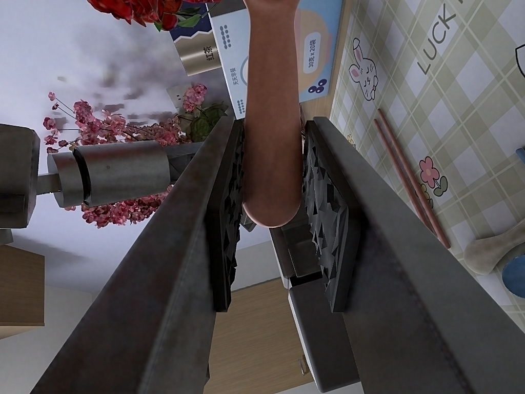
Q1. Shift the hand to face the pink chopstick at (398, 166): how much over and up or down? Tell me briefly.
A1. 7.8 inches right and 5.8 inches down to line up with the pink chopstick at (398, 166).

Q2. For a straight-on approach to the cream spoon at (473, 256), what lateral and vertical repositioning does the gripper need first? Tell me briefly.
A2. 8.7 inches right and 7.0 inches down should do it.

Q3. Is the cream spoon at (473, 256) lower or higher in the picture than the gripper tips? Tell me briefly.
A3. The cream spoon at (473, 256) is lower in the picture.

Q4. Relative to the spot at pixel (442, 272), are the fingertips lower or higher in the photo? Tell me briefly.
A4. The fingertips are higher in the photo.

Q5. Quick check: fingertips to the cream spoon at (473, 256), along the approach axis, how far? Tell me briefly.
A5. About 6.6 inches along the axis.

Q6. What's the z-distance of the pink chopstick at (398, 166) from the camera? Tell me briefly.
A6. It's roughly 18.2 inches from the lens.

